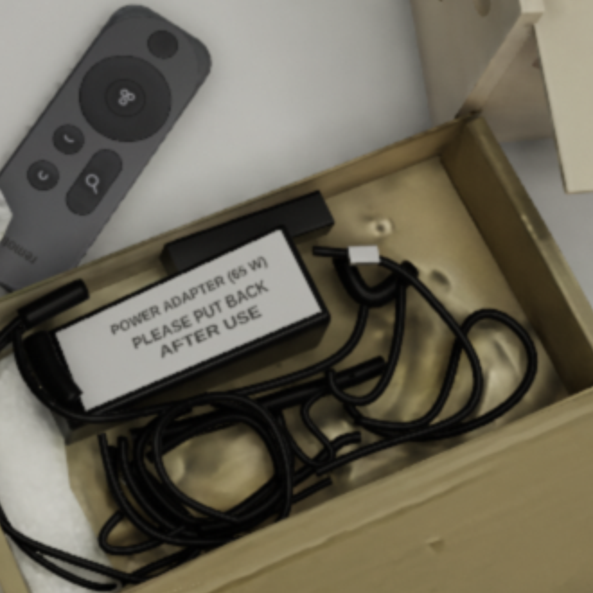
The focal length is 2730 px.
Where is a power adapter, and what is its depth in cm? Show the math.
Pixel: (151, 354)
Endpoints: (163, 246), (218, 386)
Size in pixels = sqrt((218 - 163)**2 + (386 - 246)**2) = 150 px
Physical size ~ 6.0 cm
Depth = focal length * physical size / size in pixels = 2730 * 6.0 / 150 = 109.2 cm
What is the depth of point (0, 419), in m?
1.085
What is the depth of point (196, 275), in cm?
109.5
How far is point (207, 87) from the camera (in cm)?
116.7
